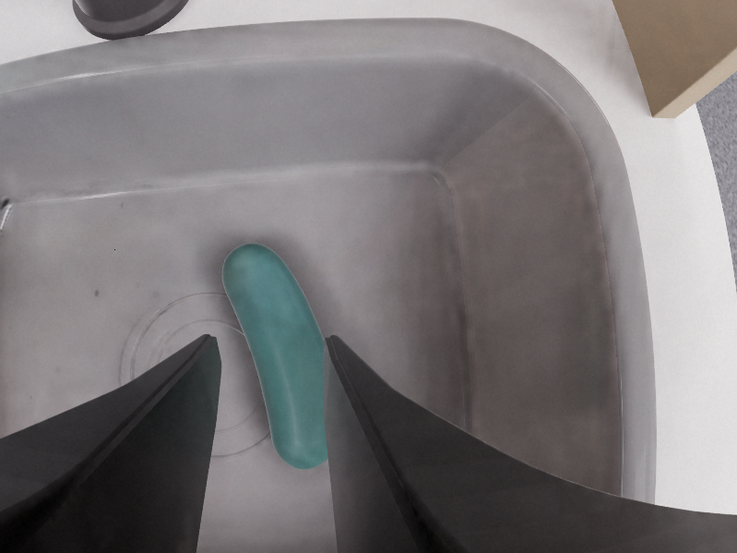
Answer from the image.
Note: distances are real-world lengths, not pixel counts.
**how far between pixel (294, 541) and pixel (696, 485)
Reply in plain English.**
It's about 12.7 centimetres.

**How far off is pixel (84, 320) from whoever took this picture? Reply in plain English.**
The camera is 16.3 centimetres from pixel (84, 320).

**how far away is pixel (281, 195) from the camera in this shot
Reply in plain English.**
17.5 centimetres, roughly.

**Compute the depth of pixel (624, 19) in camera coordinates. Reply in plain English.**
Roughly 12.3 centimetres.

